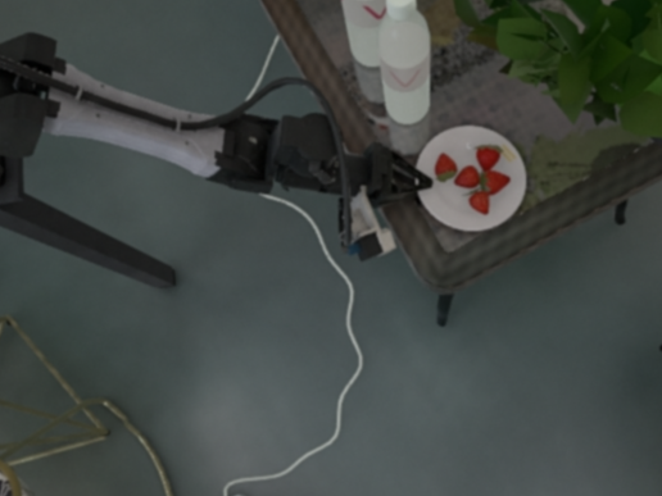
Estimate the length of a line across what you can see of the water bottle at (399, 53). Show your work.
Physical size: about 6.2 cm
Edges: (378, 53), (429, 53)
Size in pixels = 429 - 378 = 51 px
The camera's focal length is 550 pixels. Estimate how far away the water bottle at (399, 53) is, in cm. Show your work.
Distance from the camera = focal length * physical size / size in pixels = 550 * 6.2 / 51 = 66.9 cm
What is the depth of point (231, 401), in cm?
142.9
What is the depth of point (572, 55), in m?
0.534
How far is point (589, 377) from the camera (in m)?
1.374
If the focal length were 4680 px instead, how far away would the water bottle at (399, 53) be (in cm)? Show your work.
Distance from the camera = focal length * physical size / size in pixels = 4680 * 6.2 / 51 = 568.9 cm
